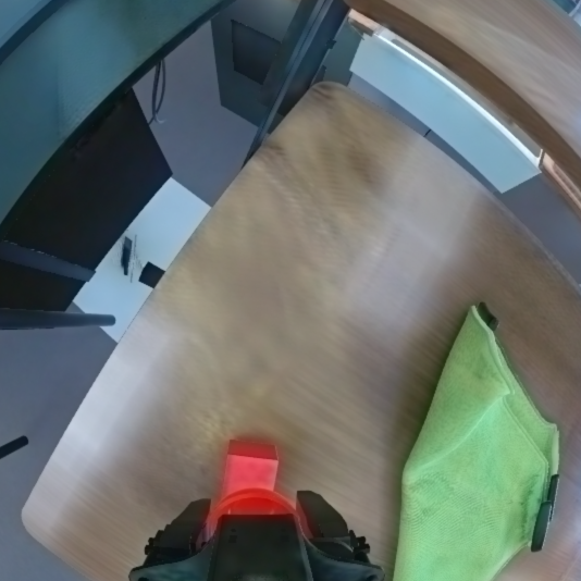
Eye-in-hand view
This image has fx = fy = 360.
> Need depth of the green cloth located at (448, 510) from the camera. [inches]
8.3
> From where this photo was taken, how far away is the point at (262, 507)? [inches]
6.8
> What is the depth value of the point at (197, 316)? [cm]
21.5
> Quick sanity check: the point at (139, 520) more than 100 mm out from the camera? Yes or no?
Yes.
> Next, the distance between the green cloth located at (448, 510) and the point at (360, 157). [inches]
10.3
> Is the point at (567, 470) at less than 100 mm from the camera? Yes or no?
No.
